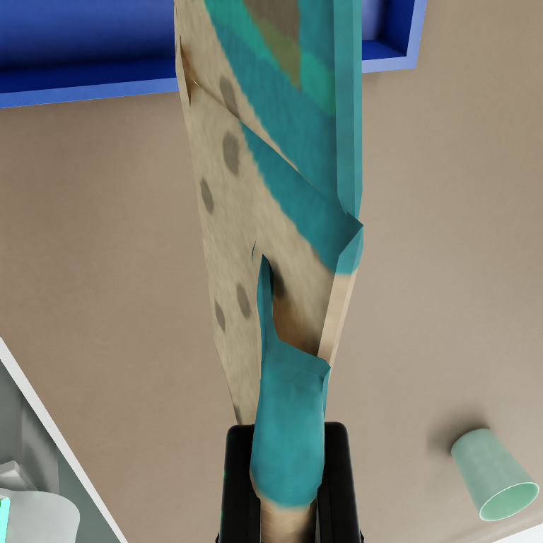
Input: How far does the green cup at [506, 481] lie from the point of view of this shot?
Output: 69.2 centimeters
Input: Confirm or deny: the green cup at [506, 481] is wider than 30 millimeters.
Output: Yes
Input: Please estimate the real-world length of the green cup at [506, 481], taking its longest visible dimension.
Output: 10.7 centimeters
